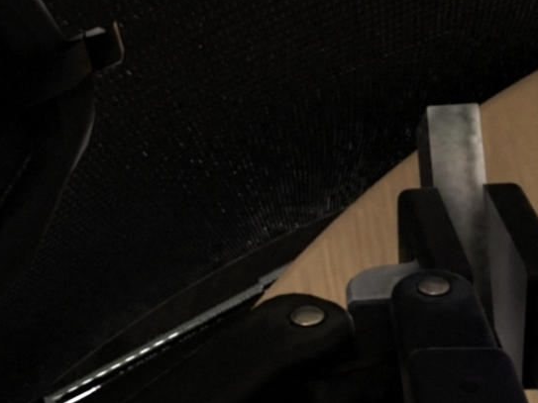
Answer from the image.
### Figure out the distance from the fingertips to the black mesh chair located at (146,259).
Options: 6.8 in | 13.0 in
13.0 in

